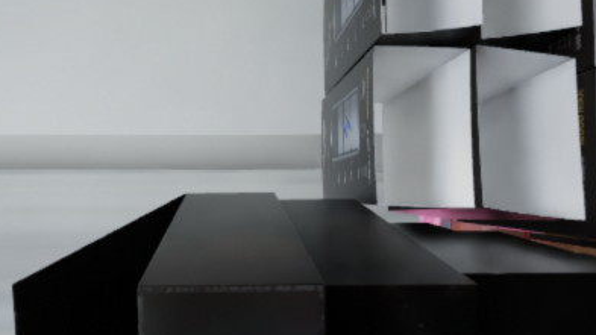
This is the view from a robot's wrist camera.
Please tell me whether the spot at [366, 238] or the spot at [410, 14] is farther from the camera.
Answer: the spot at [410, 14]
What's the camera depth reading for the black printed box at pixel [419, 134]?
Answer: 40.7 cm
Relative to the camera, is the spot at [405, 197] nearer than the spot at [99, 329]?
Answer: no
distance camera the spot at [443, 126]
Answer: 36.3 cm
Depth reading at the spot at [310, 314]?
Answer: 15.6 cm
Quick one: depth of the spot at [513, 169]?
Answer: 39.3 cm
